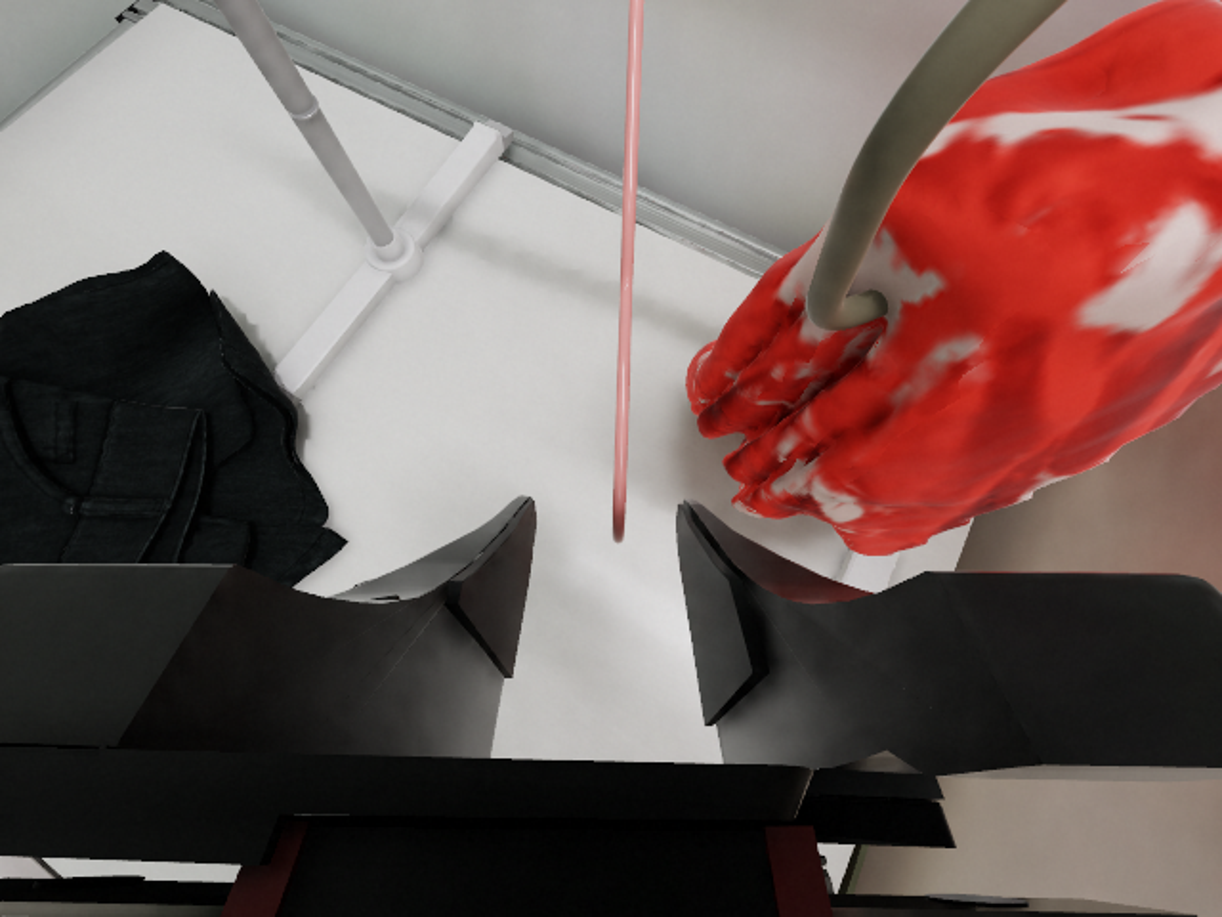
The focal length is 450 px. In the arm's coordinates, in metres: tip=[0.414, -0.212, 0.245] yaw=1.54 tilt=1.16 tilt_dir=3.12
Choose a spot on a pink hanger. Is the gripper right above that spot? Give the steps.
Pink hanger: pixel (636, 79)
Where the gripper would land: (611, 552)
Offset right in the image ≈ 0.007 m
Offset up in the image ≈ 0.084 m
Image right, in the arm's axes = (cos(yaw), sin(yaw)) = (cos(1.54), sin(1.54)) = (0.031, 1.000)
Image up, in the arm's axes = (-sin(yaw), cos(yaw)) = (-1.000, 0.031)
Move = offset right * image right + offset up * image up = 0.007 * (0.031, 1.000) + 0.084 * (-1.000, 0.031) = (-0.084, 0.010) m
New position = tip + move = (0.414, -0.212) + (-0.084, 0.010) = (0.330, -0.202) m
Distance to move = sqrt((-0.084)^2 + 0.010^2) = 0.085 m
Lined up (within 0.02 m)? 0.085 >= 0.02, so no
